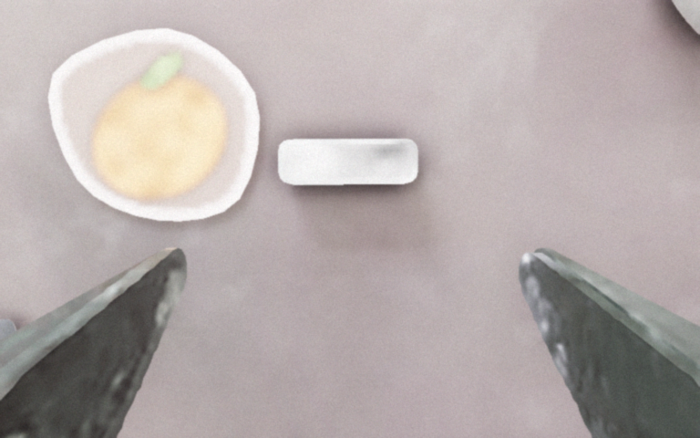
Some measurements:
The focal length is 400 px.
Give me the range from the camera to the eraser at x=298, y=155.
=> 11.2 cm
i need the depth for pixel x=159, y=107
=> 12.2 cm
How far away does the sticker at x=162, y=109 sit from the point where this was shot?
=> 12.2 cm
What's the camera depth reading for pixel x=438, y=349?
=> 12.7 cm
